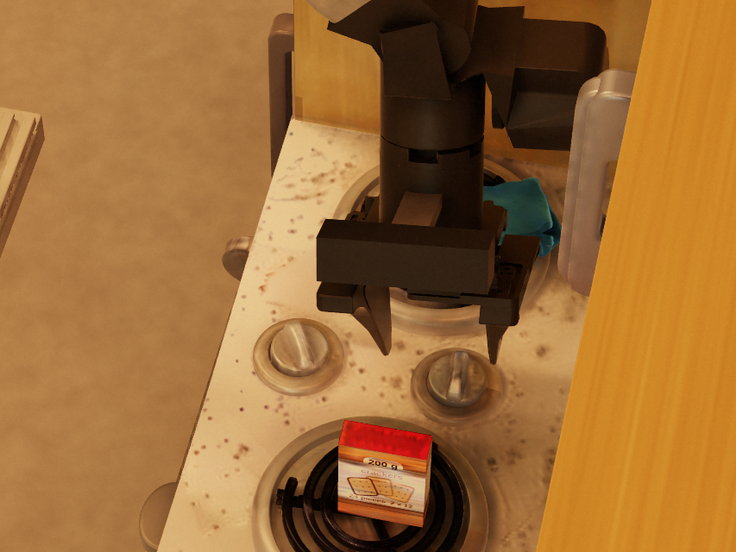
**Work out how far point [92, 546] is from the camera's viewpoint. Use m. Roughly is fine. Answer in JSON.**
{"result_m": 2.2}

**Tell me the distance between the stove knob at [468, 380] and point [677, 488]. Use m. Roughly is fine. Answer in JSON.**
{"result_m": 0.6}

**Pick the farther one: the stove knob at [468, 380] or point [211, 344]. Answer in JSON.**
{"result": "point [211, 344]"}

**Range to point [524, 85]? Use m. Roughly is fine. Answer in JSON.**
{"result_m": 1.4}

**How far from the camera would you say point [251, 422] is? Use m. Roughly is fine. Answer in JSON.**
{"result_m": 1.6}

